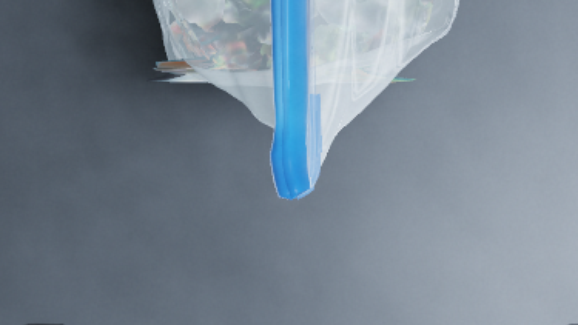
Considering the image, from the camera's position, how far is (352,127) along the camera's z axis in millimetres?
265

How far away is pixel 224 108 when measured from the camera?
0.264 m

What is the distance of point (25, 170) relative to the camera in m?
0.263

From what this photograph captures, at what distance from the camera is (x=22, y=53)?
0.864 feet

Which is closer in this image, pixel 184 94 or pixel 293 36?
pixel 293 36

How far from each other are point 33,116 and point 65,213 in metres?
0.027

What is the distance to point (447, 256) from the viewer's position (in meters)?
0.266

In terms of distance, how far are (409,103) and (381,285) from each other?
0.163 ft

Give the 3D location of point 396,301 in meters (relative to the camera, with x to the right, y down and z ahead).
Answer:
(0.029, 0.038, 0.266)

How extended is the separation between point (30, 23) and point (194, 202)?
0.210 feet

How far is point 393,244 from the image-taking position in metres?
0.266

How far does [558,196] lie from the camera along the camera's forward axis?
266mm

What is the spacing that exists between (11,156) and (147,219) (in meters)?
0.040

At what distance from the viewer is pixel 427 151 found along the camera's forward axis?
26.6 centimetres

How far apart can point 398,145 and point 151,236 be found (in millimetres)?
71

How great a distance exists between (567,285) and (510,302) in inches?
0.64

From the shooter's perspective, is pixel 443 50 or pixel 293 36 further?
pixel 443 50

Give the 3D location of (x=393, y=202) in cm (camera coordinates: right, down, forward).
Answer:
(2.8, 1.1, 26.5)

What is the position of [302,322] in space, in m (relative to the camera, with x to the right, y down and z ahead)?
(0.004, 0.043, 0.265)

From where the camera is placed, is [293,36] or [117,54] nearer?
[293,36]

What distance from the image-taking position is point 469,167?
0.266 meters
